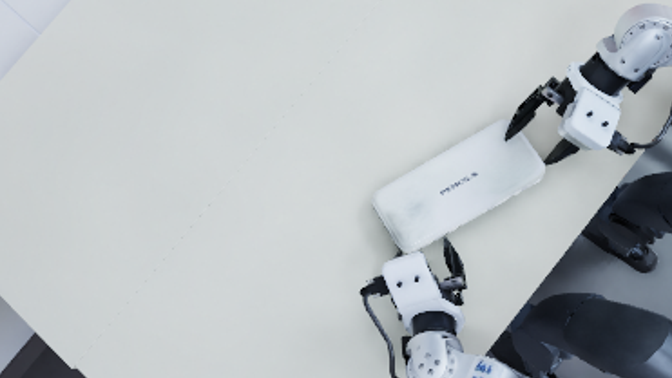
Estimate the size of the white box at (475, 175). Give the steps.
Actual size ≈ 20.2 cm
Opposite edges: (385, 227), (530, 144)
Size in pixels = √((530 − 385)² + (227 − 144)²) = 167 px
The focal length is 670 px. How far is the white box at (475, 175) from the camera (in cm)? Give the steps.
Distance from the camera = focal length × actual size / size in pixels = 670 × 20.2 / 167 = 81.0 cm
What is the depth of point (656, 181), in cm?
104.0
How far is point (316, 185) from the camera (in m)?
0.894
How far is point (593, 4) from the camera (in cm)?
88.2
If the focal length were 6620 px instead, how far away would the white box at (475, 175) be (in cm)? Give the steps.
Distance from the camera = focal length × actual size / size in pixels = 6620 × 20.2 / 167 = 800.7 cm
